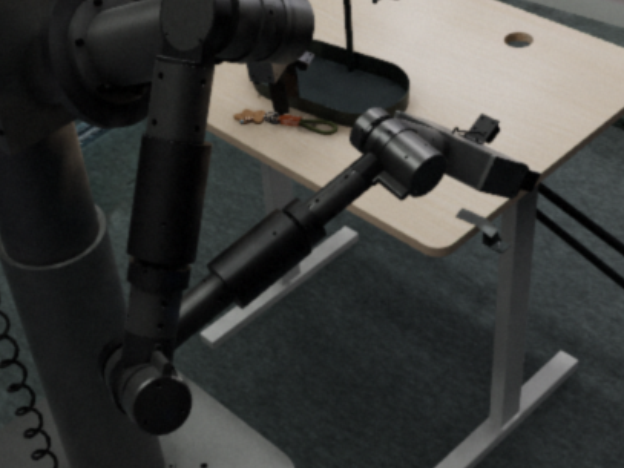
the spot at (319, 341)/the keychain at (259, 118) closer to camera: the keychain at (259, 118)
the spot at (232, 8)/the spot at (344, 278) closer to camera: the spot at (232, 8)
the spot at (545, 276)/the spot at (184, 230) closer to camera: the spot at (184, 230)
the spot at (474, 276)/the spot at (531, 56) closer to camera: the spot at (531, 56)
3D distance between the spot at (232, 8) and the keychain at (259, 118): 0.87 m
